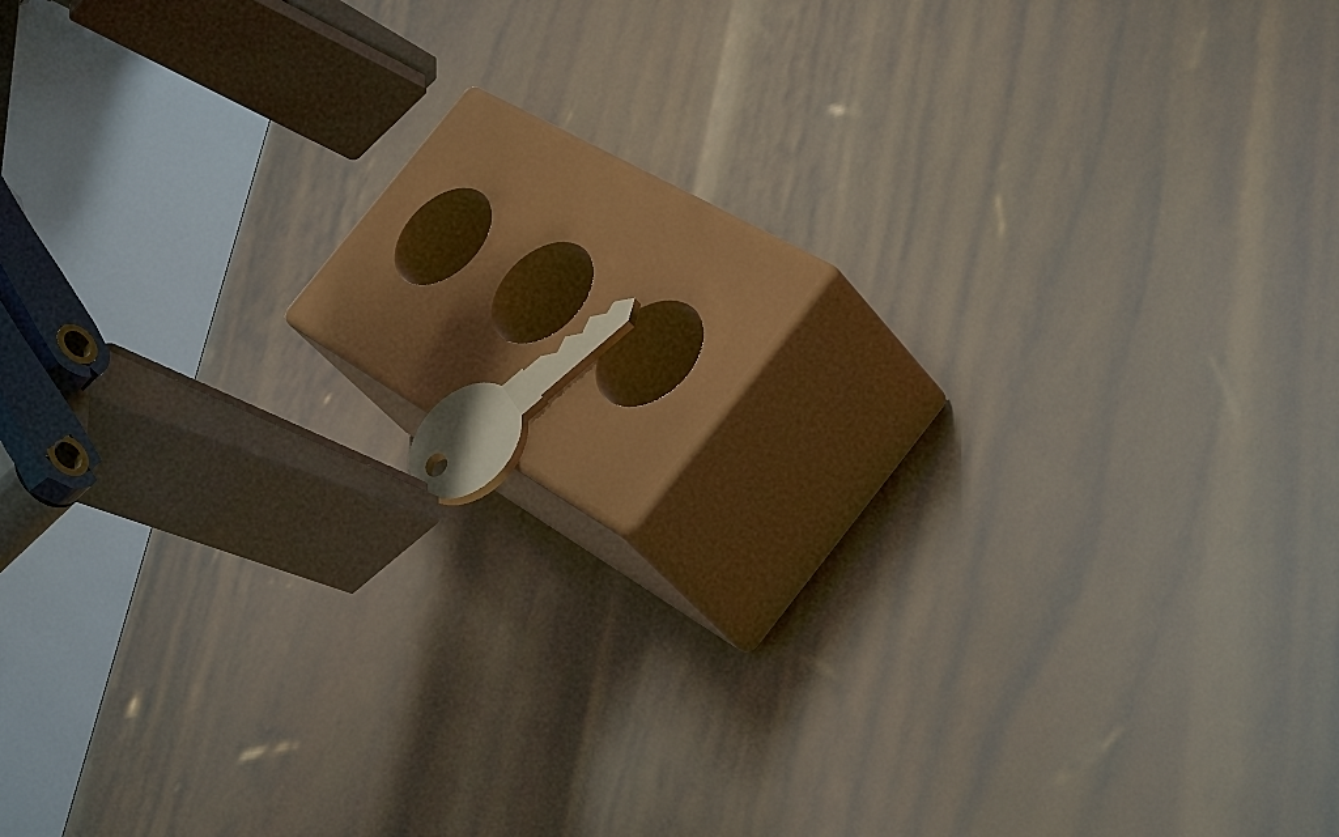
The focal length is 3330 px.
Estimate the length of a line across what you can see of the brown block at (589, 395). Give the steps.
Physical span ≈ 6.1 cm
Edge pixels: (518, 505), (714, 205)
Span in the image = √((714 − 518)² + (505 − 205)²) = 358 px
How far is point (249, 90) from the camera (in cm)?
51.7
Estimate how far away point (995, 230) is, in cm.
54.6
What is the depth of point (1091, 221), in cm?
53.6
